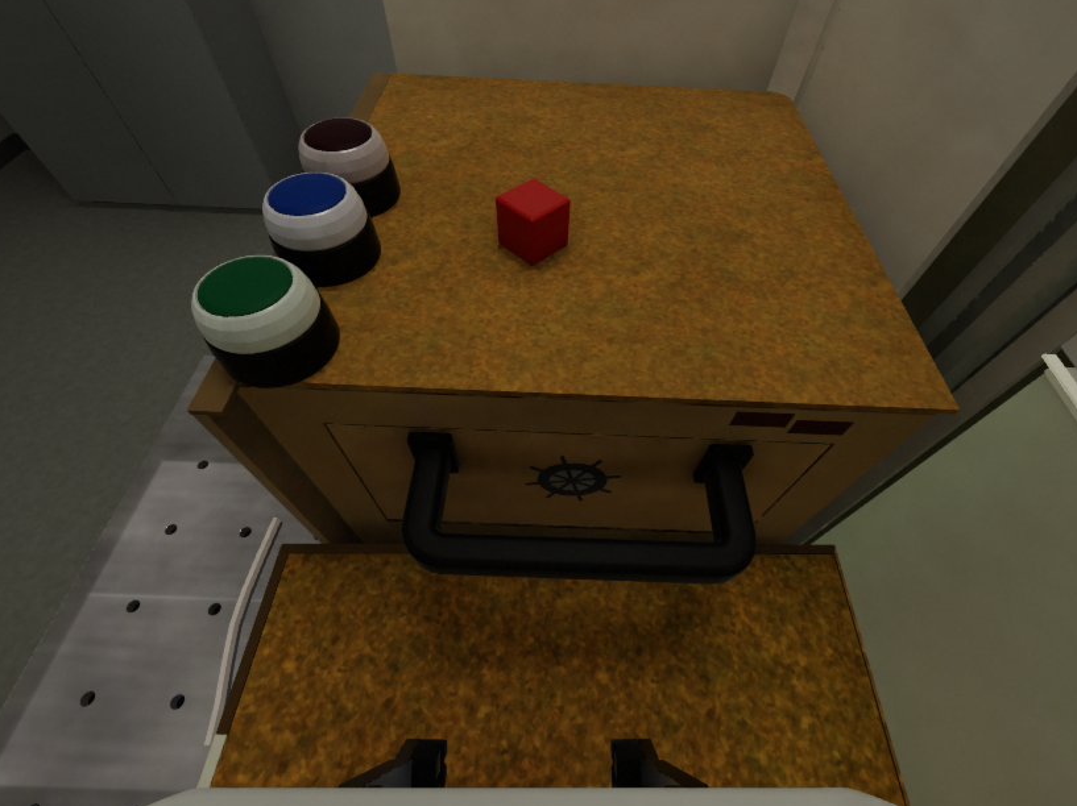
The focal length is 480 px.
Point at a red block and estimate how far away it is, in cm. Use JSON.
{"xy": [533, 202], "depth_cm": 31.1}
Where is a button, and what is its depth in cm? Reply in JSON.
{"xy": [272, 356], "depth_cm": 24.9}
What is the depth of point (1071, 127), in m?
0.323
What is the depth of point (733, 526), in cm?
29.0
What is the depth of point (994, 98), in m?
0.260
